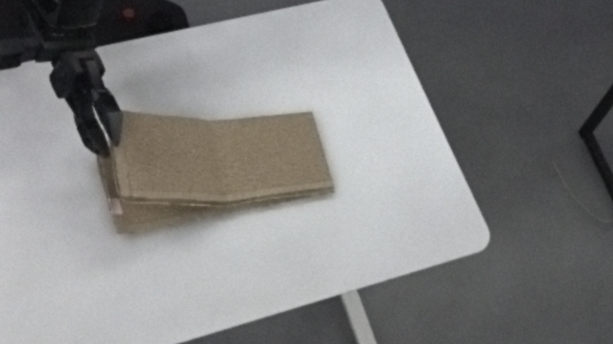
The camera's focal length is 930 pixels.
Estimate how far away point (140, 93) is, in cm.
169.1
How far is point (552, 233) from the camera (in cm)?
259.1
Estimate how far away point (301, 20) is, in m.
1.818
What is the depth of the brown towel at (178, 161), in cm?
163.8
